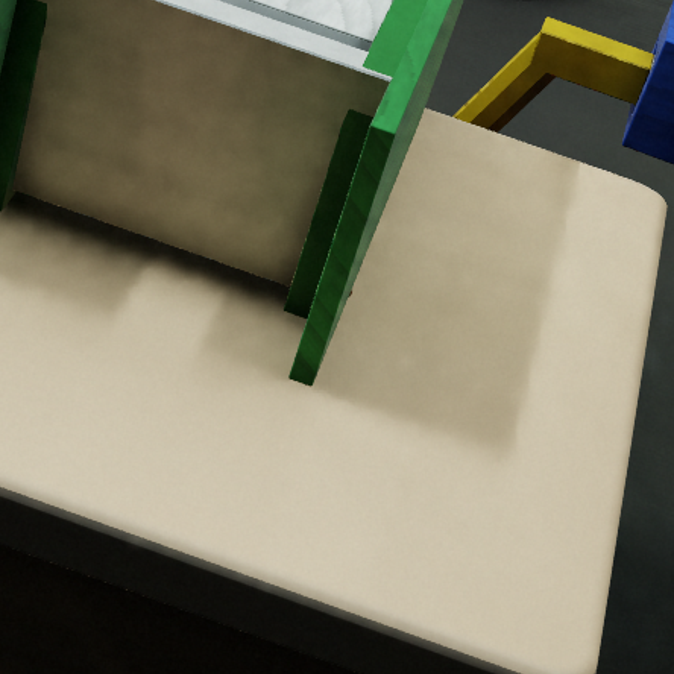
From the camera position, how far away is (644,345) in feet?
1.127

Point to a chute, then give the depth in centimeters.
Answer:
(248, 119), 30.7 centimeters

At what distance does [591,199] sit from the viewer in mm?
381

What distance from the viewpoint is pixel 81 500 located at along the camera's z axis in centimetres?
26.8

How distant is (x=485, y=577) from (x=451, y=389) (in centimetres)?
4.3

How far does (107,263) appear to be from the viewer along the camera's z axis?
0.317 meters

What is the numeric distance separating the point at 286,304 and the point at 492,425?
0.035 meters

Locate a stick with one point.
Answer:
(591, 55)

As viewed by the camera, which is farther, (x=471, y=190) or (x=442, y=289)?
(x=471, y=190)

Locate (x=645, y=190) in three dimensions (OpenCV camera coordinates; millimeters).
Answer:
(54, -26, 390)

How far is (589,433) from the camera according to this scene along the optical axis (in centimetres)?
31.5

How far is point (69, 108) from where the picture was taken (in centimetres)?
31.3

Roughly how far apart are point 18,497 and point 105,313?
0.045 m

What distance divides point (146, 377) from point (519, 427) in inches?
2.12

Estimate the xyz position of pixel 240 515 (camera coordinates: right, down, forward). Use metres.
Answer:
(-0.012, 0.022, 0.275)

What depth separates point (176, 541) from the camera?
0.267 meters

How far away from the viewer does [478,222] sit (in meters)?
0.362

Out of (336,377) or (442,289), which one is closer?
(336,377)

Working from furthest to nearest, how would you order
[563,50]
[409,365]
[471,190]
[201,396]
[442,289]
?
[563,50] > [471,190] > [442,289] > [409,365] > [201,396]
